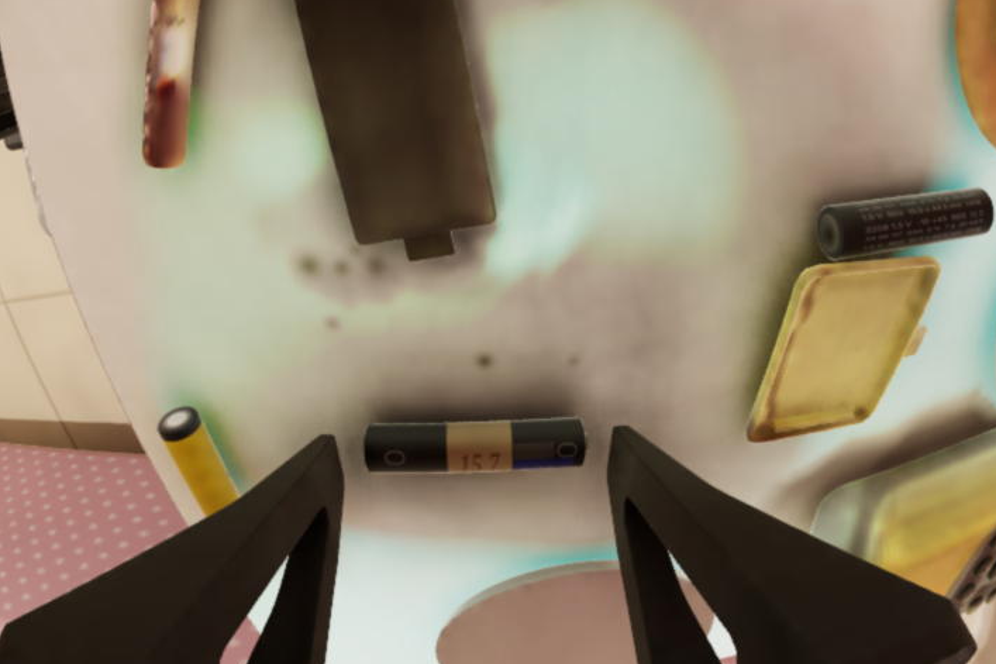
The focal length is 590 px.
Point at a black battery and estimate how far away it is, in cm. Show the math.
Location: (383, 441)
Opposite edges: (363, 450), (587, 442)
Apparent size = sqrt((587 - 363)^2 + (450 - 442)^2) = 224 px
Physical size: about 4.4 cm
Distance from the camera = focal length * physical size / apparent size = 590 * 4.4 / 224 = 11.6 cm
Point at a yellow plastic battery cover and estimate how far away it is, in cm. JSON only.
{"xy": [853, 350], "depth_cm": 10.6}
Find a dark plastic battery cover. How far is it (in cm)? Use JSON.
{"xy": [402, 102], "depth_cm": 8.8}
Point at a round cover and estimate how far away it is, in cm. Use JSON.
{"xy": [558, 653], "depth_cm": 15.2}
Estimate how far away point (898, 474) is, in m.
0.12
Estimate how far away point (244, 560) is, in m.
0.06
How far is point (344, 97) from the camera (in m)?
0.09
